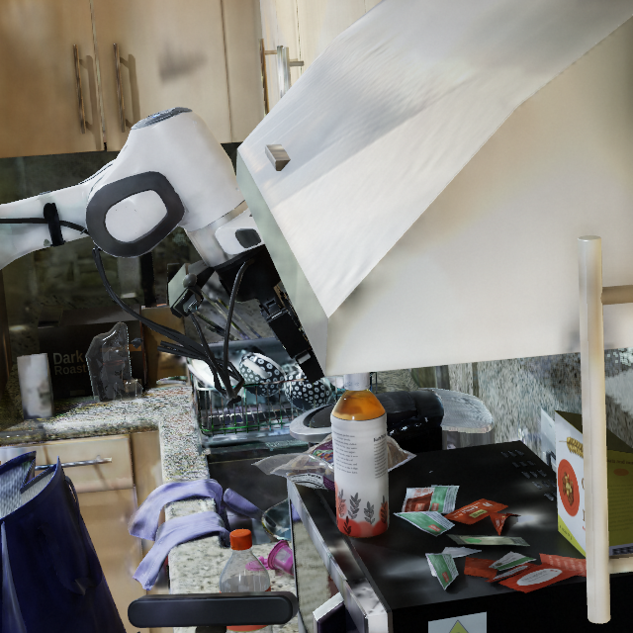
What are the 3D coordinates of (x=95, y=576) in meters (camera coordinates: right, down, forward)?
(-0.371, 0.435, 2.409)

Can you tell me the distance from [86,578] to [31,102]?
1345 mm

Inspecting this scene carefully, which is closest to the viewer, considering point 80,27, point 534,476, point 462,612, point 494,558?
point 462,612

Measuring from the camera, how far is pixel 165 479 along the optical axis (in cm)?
285.0

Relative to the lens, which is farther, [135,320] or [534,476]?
[135,320]

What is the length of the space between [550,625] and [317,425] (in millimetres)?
652

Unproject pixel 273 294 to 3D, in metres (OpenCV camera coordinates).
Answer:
(-0.049, -0.025, 1.632)

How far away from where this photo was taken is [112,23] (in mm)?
3297

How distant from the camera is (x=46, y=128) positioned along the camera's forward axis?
3.334 meters

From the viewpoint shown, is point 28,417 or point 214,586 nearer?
point 214,586

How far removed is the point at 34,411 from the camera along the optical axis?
3.282 meters

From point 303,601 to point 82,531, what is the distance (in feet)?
1.998

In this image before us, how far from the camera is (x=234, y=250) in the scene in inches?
63.14

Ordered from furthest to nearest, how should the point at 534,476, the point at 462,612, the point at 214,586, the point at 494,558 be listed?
the point at 214,586 > the point at 534,476 > the point at 494,558 > the point at 462,612

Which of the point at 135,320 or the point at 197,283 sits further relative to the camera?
the point at 135,320

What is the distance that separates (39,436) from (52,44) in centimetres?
89.7

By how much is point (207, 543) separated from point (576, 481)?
1013 mm

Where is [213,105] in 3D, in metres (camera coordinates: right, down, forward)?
(-0.242, -0.495, 3.365)

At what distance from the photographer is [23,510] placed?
7.319 ft

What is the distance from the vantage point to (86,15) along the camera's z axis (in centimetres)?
328.7

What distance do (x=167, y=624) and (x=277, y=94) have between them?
1784 millimetres

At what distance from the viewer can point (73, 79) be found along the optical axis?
331.6 cm

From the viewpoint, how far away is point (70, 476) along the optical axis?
129.54 inches
